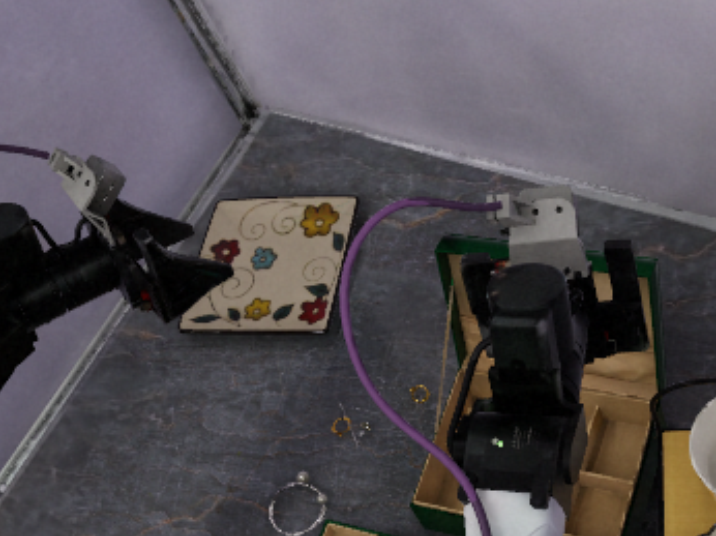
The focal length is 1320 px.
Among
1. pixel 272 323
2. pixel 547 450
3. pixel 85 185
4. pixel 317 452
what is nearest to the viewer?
pixel 547 450

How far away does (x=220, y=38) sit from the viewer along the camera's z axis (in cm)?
180.7

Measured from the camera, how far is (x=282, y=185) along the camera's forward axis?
180.9cm

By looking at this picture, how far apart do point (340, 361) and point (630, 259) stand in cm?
64.1

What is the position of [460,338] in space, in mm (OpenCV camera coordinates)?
(114, 78, 1471)

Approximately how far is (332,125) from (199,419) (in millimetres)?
476

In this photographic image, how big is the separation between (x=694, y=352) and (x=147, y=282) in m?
0.622

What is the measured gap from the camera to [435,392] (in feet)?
5.075

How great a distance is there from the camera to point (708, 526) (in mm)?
1182

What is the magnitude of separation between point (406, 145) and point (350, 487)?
1.690 ft

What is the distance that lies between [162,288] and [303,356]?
42.3 centimetres

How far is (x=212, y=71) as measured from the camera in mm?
1843

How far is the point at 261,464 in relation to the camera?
1565 mm

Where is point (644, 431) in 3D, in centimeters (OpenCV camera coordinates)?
(31.0, 17.6, 142.9)

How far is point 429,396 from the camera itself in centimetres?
154.6

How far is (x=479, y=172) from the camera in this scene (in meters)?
1.714

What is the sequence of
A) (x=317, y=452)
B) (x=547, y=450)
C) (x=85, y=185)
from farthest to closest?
(x=317, y=452) > (x=85, y=185) > (x=547, y=450)

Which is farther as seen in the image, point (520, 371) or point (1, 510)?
point (1, 510)

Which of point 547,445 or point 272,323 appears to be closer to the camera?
point 547,445

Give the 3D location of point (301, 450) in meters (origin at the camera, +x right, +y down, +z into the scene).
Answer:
(-0.067, 0.213, 1.559)

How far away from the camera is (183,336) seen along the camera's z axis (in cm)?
171.2

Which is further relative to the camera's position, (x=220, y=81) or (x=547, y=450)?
(x=220, y=81)

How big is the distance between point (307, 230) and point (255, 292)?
109 millimetres
